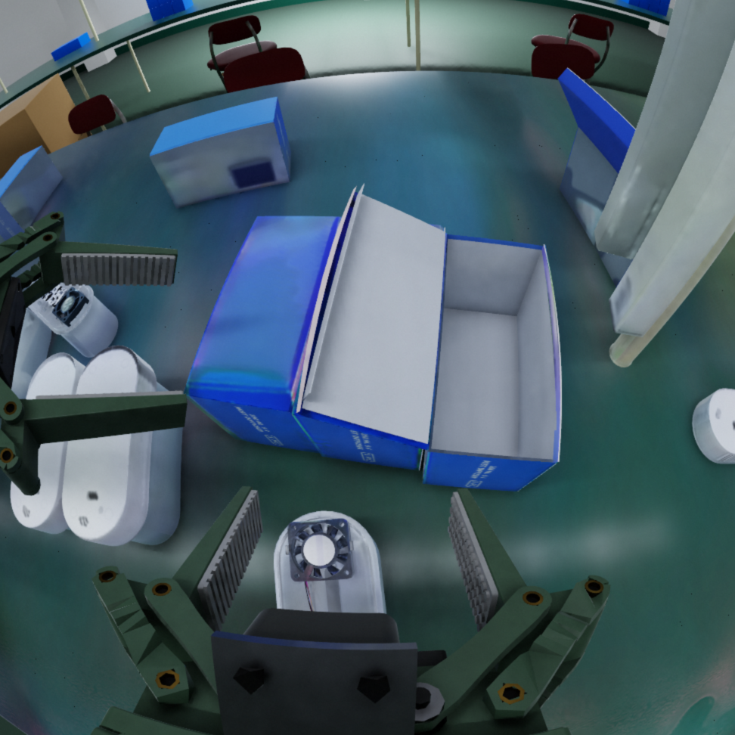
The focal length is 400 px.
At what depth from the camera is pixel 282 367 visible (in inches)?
10.25

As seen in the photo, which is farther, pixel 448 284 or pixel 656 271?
pixel 448 284

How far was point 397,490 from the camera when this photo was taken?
1.038ft

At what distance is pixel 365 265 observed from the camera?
0.25m

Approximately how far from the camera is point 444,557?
28.8cm

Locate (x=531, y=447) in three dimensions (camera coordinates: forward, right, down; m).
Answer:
(0.280, 0.123, 0.060)

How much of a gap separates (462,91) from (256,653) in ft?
2.73

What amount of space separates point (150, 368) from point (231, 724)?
32.7 cm

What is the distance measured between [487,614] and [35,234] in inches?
10.56

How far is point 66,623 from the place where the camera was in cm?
26.5

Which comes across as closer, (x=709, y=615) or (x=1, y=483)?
(x=709, y=615)

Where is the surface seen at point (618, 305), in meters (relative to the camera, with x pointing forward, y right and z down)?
(0.279, 0.204, -0.050)

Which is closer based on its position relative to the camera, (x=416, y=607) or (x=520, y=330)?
(x=416, y=607)

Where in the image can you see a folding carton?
[231,146]

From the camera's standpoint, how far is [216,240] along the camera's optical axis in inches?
18.54

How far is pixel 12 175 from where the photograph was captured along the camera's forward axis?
1.716 feet

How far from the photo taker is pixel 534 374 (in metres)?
0.30

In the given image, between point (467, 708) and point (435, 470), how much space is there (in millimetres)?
208
